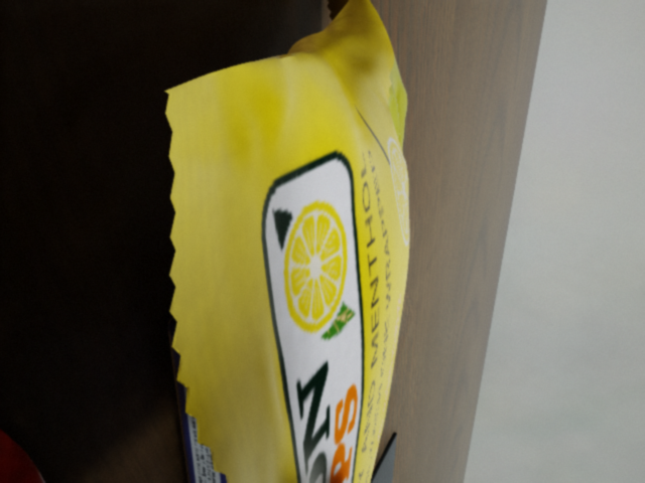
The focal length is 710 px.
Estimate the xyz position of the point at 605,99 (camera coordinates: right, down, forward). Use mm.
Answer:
(242, -122, 611)

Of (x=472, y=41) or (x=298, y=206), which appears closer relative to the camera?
(x=298, y=206)

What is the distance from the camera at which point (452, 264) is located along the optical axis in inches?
18.75

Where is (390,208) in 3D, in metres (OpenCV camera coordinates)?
(0.009, -0.005, 0.099)

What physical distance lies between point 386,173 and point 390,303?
0.018m

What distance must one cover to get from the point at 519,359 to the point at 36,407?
32.87 inches

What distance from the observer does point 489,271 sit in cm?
64.6

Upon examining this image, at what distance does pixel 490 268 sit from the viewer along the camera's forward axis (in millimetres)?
646

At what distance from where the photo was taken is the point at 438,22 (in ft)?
0.969

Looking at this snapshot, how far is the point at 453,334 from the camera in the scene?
0.567 metres

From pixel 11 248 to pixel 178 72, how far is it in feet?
0.166

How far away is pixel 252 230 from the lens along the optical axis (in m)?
0.063

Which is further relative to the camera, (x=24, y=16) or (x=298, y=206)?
(x=24, y=16)

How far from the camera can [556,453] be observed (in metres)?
1.009

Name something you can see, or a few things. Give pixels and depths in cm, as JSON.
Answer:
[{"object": "yellow snack bag", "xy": [254, 270], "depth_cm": 6.4}]

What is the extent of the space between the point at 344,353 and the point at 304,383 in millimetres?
10

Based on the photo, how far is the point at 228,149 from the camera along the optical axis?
0.058 metres

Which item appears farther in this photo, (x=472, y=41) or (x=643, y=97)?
(x=643, y=97)
